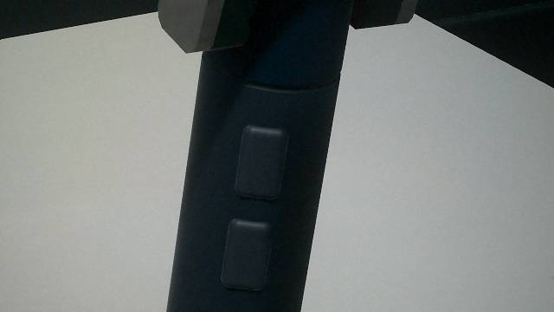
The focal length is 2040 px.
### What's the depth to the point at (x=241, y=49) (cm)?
47.6 centimeters.

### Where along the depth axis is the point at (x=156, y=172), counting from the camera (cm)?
113.1 centimeters.

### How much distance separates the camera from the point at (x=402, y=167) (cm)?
116.5 centimeters.

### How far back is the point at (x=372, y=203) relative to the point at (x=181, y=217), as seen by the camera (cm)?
61.3 centimeters.

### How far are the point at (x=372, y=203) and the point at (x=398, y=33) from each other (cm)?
25.9 centimeters.

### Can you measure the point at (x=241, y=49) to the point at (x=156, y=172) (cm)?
65.8 centimeters.

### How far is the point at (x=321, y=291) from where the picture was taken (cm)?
102.4 centimeters.

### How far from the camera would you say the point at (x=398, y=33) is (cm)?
135.4 centimeters.

